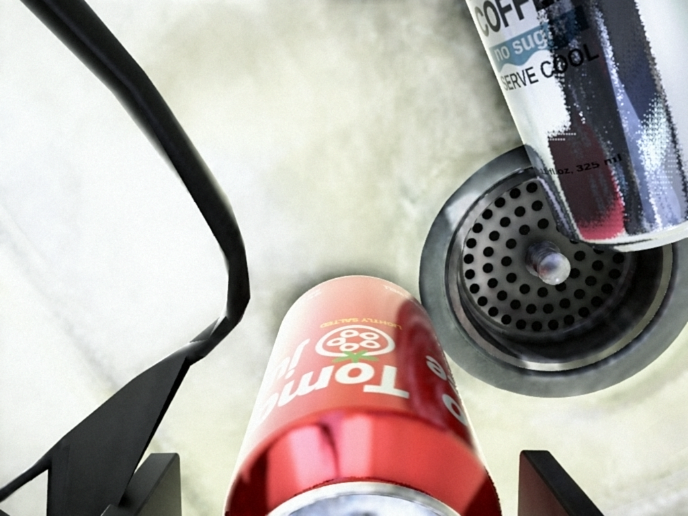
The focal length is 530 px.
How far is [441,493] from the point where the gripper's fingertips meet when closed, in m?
0.045

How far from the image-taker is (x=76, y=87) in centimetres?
19.8

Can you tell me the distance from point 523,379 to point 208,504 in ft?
0.509

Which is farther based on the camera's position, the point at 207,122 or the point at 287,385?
the point at 207,122

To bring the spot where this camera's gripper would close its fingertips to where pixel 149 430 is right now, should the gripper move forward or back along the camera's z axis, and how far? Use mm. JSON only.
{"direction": "back", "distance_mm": 33}

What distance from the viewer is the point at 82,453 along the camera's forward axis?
0.397ft

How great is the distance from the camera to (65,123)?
0.663 feet

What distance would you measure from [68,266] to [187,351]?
0.128m

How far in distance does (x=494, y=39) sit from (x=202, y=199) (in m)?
0.112

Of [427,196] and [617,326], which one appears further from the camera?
[617,326]

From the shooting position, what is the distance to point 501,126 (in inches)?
7.69

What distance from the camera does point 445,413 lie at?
125 millimetres

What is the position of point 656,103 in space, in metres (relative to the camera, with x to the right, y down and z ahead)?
(0.082, -0.040, 0.138)

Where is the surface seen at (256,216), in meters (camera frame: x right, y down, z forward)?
(-0.035, -0.017, 0.210)

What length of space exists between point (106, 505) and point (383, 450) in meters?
0.058

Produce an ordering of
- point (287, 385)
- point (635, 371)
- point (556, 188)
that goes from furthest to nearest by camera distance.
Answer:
point (635, 371) → point (556, 188) → point (287, 385)

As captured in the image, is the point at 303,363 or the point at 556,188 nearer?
the point at 303,363

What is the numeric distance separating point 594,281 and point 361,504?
0.174 meters

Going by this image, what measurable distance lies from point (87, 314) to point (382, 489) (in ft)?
0.565

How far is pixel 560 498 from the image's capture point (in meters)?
0.109

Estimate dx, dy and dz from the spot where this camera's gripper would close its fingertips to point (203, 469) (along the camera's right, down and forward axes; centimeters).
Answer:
(-6.6, 4.1, 9.7)

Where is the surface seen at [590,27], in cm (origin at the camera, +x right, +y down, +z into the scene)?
(6.3, -5.9, 13.4)

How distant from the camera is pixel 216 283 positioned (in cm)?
21.9

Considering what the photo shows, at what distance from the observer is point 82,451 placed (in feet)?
0.398

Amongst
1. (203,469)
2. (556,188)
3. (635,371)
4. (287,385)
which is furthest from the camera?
(203,469)

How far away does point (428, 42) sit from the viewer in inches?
7.41

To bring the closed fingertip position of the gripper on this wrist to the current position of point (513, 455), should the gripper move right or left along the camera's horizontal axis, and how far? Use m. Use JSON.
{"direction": "right", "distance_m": 0.073}
